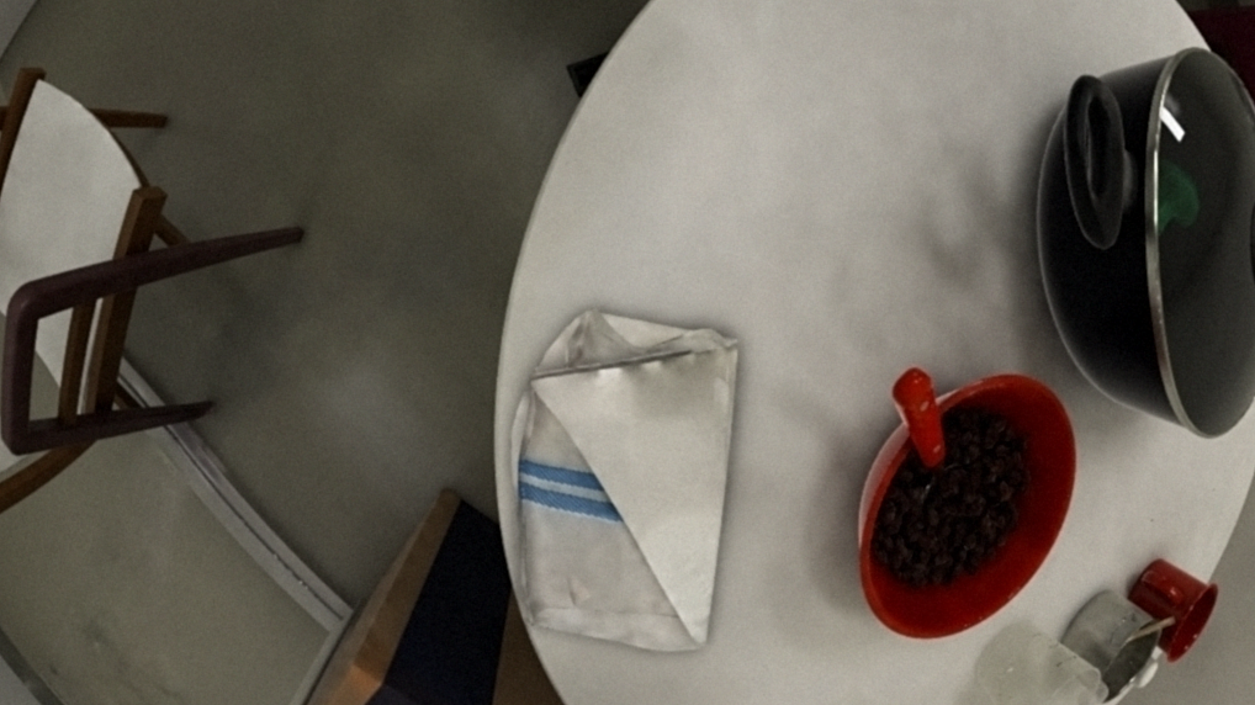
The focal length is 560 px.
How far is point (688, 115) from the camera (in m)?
0.256
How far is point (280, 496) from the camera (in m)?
1.036
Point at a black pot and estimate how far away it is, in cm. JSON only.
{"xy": [1097, 211], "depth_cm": 17.3}
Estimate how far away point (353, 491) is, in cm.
104.9
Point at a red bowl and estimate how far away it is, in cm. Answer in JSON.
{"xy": [1048, 435], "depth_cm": 26.8}
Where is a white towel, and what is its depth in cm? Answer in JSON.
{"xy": [650, 557], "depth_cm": 29.0}
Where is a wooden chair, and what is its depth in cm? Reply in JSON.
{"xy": [42, 268], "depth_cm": 52.8}
